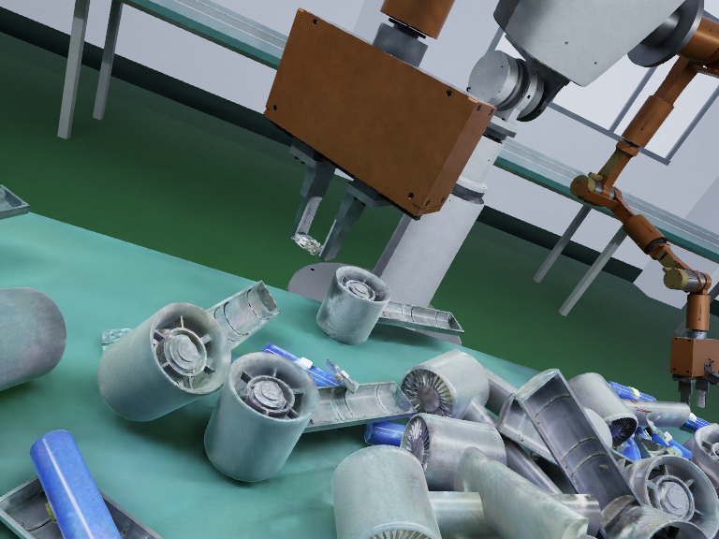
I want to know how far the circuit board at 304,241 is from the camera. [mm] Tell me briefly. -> Estimated at 384 mm.
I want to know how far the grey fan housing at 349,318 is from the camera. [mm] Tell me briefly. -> Estimated at 403 mm.
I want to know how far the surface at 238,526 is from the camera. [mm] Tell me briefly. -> Estimated at 245 mm.
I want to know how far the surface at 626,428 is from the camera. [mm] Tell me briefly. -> Estimated at 429 mm.
